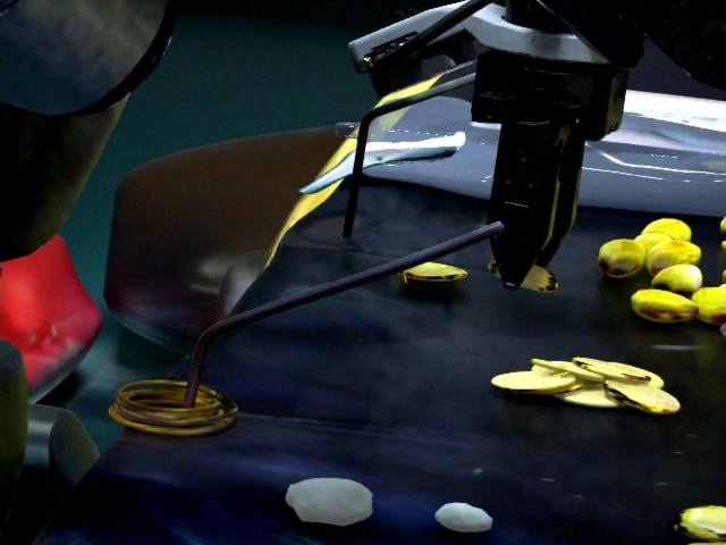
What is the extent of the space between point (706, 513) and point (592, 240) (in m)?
0.512

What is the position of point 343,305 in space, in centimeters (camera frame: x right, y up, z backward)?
(-0.9, -1.5, -134.2)

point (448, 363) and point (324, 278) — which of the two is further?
point (324, 278)

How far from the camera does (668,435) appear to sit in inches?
45.75

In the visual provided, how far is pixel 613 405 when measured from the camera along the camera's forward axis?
119.2cm

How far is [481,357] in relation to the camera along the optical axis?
126.6 cm

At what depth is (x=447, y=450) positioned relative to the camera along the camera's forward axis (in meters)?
1.113

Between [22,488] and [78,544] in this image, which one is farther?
[22,488]

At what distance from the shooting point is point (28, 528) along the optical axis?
133.9 cm

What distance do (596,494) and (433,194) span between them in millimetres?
581

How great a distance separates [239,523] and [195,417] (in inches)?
4.49

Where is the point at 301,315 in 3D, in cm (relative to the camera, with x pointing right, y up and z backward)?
(-2.8, -1.9, -131.6)

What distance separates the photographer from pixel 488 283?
141.6 centimetres

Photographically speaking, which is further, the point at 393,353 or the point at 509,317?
the point at 509,317

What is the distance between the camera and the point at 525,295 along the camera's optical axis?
4.579 feet

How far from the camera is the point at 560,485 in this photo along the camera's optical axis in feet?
3.539

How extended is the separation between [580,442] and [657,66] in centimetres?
113.7

